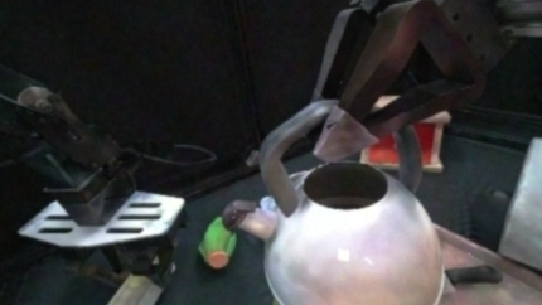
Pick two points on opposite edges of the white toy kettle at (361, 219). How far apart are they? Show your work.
Real size ~ 11.6 cm
Edge pixels: (269, 284), (420, 179)
Size in pixels = sqrt((420 - 269)**2 + (284 - 179)**2) = 184 px
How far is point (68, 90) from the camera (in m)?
0.339
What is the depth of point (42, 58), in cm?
31.6
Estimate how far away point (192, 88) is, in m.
0.430
